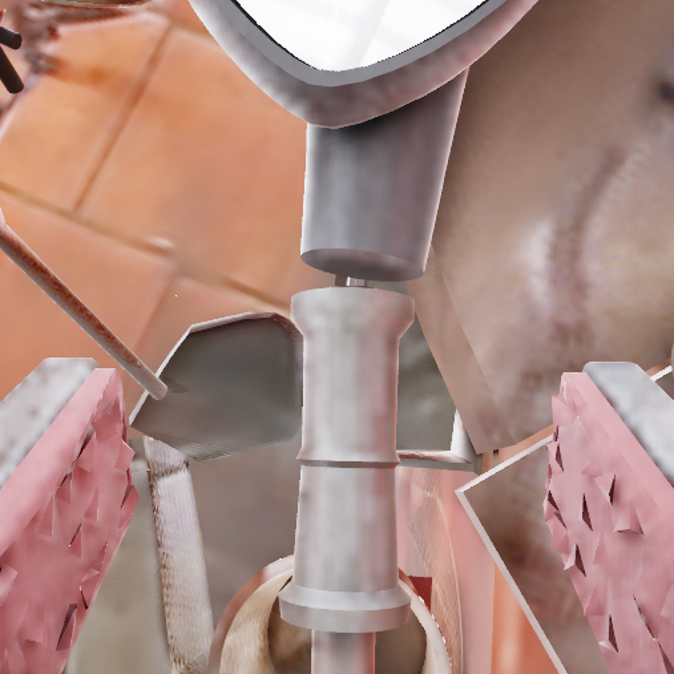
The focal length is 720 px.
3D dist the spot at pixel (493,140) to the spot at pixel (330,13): 2 inches
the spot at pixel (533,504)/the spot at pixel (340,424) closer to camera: the spot at pixel (340,424)
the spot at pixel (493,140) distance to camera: 5 inches
